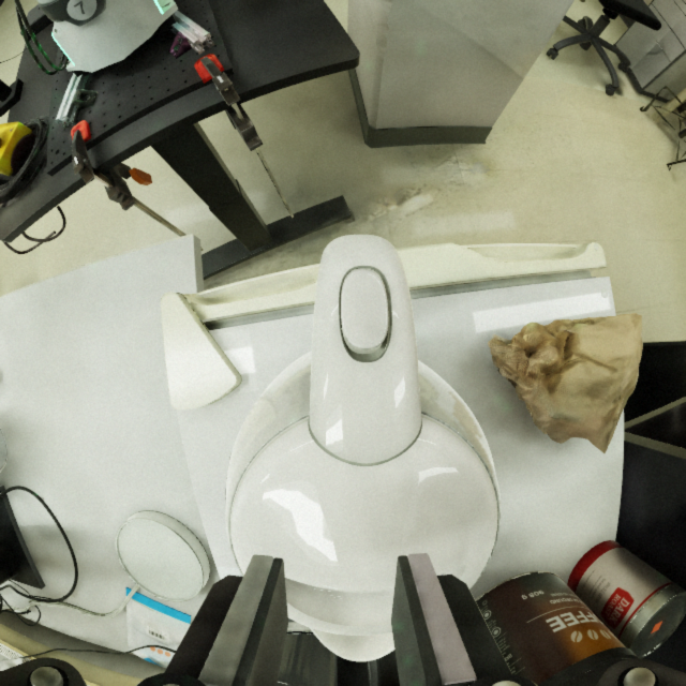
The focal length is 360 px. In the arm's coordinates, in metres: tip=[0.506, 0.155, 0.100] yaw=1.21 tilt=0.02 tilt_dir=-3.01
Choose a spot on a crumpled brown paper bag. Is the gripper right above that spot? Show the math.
Crumpled brown paper bag: at (553, 378)
Spot straight below the gripper: (342, 525)
Error right in the image: about 0.175 m
Error up in the image: about 0.031 m
Image right, in the arm's axes = (cos(yaw), sin(yaw)) = (cos(1.21), sin(1.21)) = (0.353, 0.936)
Image up, in the arm's axes = (-sin(yaw), cos(yaw)) = (-0.936, 0.353)
Move = error right * image right + error up * image up = 0.175 * (0.353, 0.936) + 0.031 * (-0.936, 0.353) = (0.033, 0.175) m
Goal = tip + move = (0.506, 0.155) + (0.033, 0.175) = (0.539, 0.330) m
Distance to move = sqrt(0.033^2 + 0.175^2) = 0.178 m
Lined up (within 0.02 m)? 0.178 >= 0.02, so no
